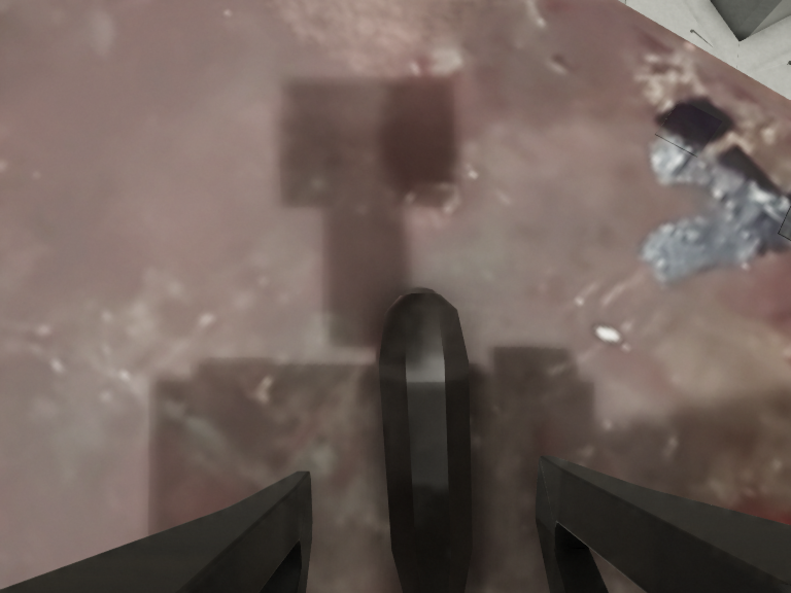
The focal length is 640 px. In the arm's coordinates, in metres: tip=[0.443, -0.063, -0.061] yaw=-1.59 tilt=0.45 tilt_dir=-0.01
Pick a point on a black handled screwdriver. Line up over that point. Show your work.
Black handled screwdriver: pixel (420, 490)
Spot straight below the gripper: (422, 488)
Offset right in the image ≈ -0.001 m
Offset up in the image ≈ -0.001 m
Image right, in the arm's axes = (cos(yaw), sin(yaw)) = (cos(-1.59), sin(-1.59)) = (-0.019, -1.000)
Image up, in the arm's axes = (-sin(yaw), cos(yaw)) = (1.000, -0.019)
Move = offset right · image right + offset up · image up = -0.001 · (-0.019, -1.000) + (-0.001) · (1.000, -0.019) = (-0.001, 0.001) m
Target = tip + move = (0.443, -0.063) + (-0.001, 0.001) = (0.442, -0.062) m
Length of the move = √((-0.001)² + 0.001²) = 0.001 m
Lined up before moving (within 0.02 m)? 0.001 < 0.02, so yes
